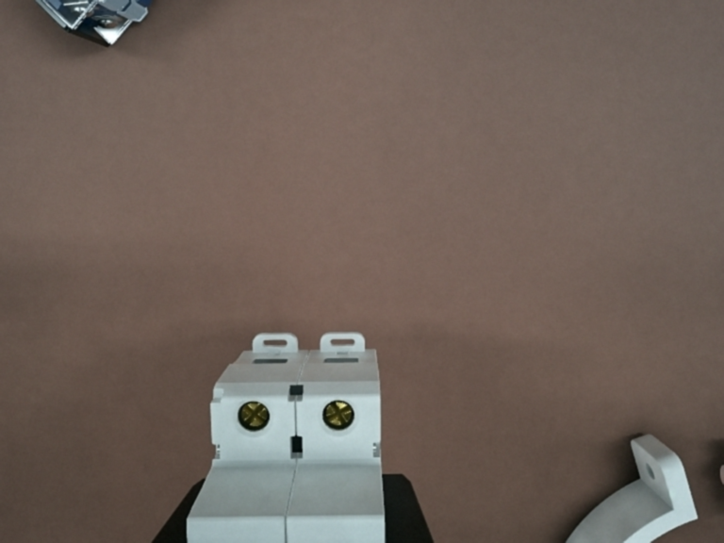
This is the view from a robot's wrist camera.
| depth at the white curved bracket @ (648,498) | 0.231 metres |
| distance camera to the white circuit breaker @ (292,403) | 0.143 metres |
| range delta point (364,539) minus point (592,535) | -0.110 metres |
